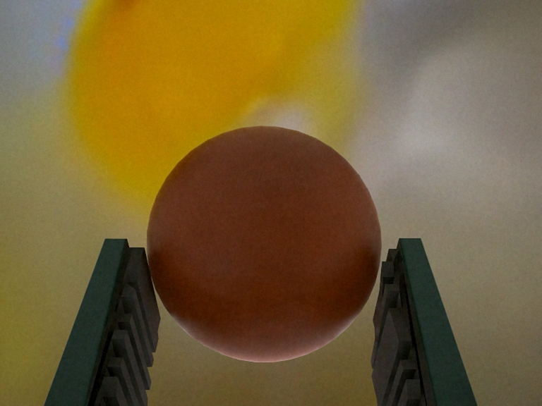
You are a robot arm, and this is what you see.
**Depth reading at the dark brown egg at pixel <300, 261>? (in centimeters)**
9.5 cm

**Depth reading at the surface at <97, 274>? (in centimeters)**
9.8 cm

**Depth reading at the surface at <20, 284>? (in centimeters)**
14.1 cm

**Depth reading at the surface at <332, 293>? (in centimeters)**
9.8 cm

**Depth reading at the surface at <4, 233>? (in centimeters)**
14.0 cm

**Depth reading at the surface at <404, 208>? (in centimeters)**
16.6 cm

